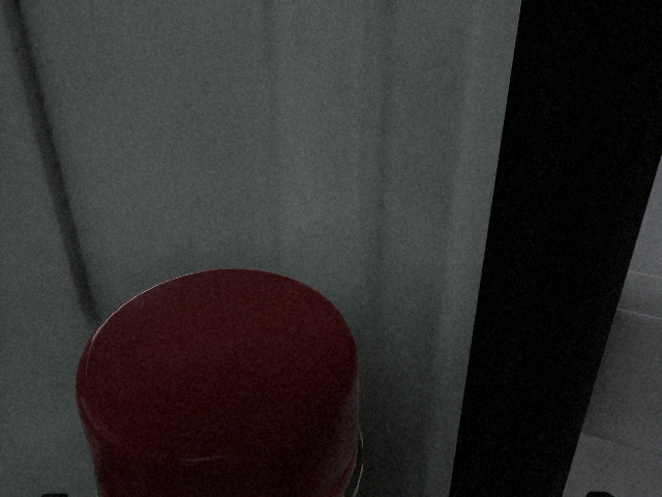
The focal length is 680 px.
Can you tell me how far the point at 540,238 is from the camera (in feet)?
0.430

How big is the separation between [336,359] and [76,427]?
0.254ft

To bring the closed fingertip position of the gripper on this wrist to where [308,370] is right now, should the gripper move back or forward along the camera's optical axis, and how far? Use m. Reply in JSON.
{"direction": "back", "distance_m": 0.024}

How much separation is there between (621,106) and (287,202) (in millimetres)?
61

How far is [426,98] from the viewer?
99mm

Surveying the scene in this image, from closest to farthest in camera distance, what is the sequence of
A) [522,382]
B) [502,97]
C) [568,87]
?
[502,97], [568,87], [522,382]

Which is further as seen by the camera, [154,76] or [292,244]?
[292,244]

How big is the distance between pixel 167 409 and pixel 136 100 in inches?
2.15

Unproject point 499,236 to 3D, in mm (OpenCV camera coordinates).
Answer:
(32, -2, 129)

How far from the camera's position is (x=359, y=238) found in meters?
0.124

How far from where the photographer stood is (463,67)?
90 millimetres

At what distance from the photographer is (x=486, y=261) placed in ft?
0.431

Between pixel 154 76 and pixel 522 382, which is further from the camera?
pixel 522 382

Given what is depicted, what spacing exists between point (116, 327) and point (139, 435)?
1.6 centimetres

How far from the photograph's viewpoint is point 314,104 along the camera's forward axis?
10.8 cm

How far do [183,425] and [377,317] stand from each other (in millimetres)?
72

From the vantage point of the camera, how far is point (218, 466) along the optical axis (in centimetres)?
6.2

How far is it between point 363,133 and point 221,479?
0.219 ft

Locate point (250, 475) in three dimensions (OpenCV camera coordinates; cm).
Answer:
(-0.7, 2.1, 6.3)

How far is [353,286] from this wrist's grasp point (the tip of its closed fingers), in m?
0.048

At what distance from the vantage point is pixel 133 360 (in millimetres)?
72

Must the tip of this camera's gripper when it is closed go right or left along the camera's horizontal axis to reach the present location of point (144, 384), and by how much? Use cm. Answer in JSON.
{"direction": "left", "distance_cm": 1.8}

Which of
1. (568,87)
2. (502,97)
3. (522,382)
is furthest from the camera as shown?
(522,382)

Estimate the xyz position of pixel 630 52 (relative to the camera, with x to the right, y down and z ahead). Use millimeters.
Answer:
(50, -33, 112)

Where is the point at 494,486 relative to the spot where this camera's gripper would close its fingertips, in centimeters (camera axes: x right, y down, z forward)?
(4.3, 2.1, 7.8)

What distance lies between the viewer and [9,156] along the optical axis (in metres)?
0.098
